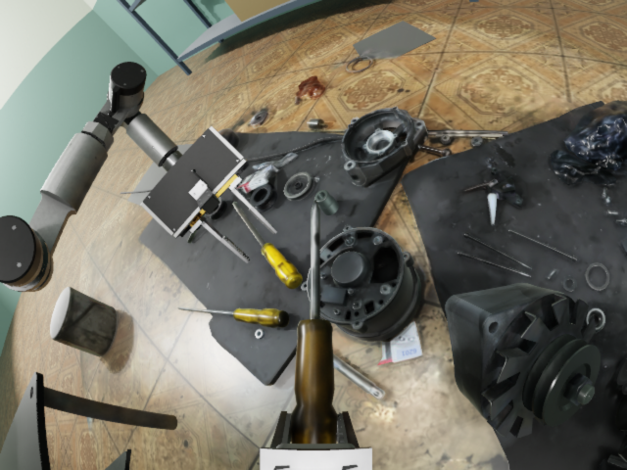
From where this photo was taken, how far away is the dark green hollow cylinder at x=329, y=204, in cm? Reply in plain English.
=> Relative to the camera, the dark green hollow cylinder at x=329, y=204 sits at a depth of 50 cm.
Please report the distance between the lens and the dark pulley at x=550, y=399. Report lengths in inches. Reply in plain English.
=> From the viewpoint of this photo, the dark pulley at x=550, y=399 is 6 in away.
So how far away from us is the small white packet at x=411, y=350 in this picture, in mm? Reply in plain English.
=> From where the picture was taken, the small white packet at x=411, y=350 is about 349 mm away.
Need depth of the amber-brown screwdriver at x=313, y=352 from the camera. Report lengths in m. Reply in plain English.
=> The camera is separated from the amber-brown screwdriver at x=313, y=352 by 0.17 m.
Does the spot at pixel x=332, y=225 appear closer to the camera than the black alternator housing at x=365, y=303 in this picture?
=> nope
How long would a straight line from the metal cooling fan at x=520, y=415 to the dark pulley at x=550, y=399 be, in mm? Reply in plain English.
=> Measured in 3D, the distance from the metal cooling fan at x=520, y=415 to the dark pulley at x=550, y=399 is 48 mm.
